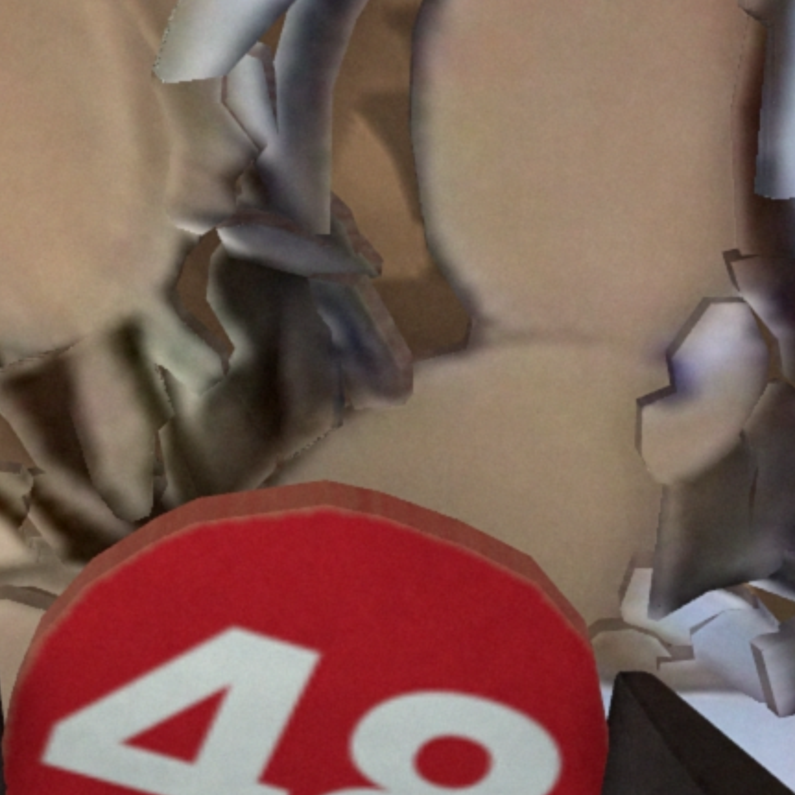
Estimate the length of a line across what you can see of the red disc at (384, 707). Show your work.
True size ≈ 5.2 cm
Opposite edges: (9, 707), (604, 707)
Size in pixels = 604 − 9 = 595 px
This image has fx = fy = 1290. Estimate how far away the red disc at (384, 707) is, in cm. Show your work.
Distance = focal length × true size / size in pixels = 1290 × 5.2 / 595 = 11.3 cm
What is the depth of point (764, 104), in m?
0.131
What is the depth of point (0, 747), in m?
0.116
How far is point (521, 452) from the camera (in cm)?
15.4
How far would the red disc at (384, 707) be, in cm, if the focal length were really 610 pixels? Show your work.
Distance = focal length × true size / size in pixels = 610 × 5.2 / 595 = 5.3 cm
